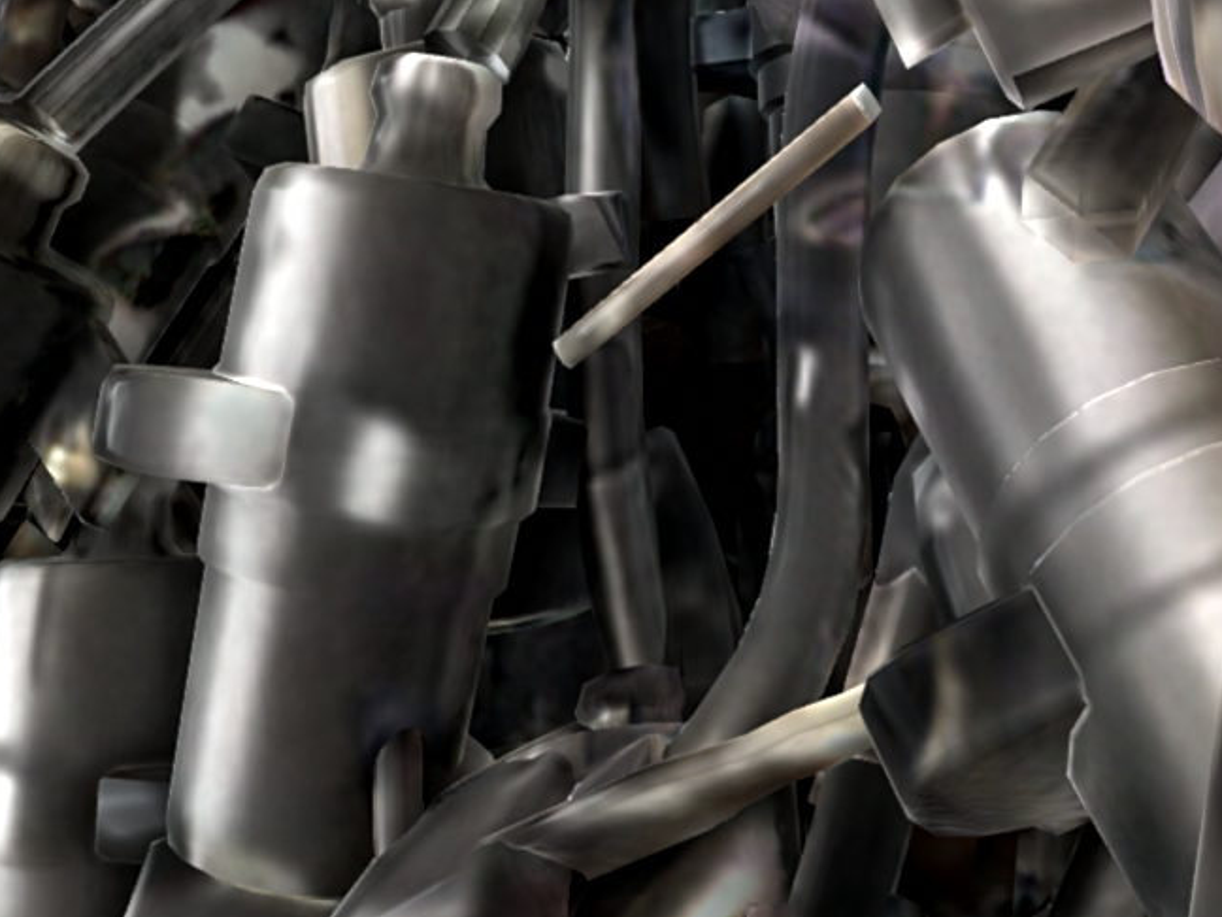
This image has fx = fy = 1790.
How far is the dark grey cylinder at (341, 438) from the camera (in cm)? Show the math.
Real size ≈ 6.1 cm
Edge pixels: (167, 828), (501, 81)
Apparent size = √((501 − 167)² + (828 − 81)²) = 818 px
Depth = focal length × real size / apparent size = 1790 × 6.1 / 818 = 13.3 cm
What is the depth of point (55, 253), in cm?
15.7
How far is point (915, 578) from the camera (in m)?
0.123
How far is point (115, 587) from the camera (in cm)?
14.6
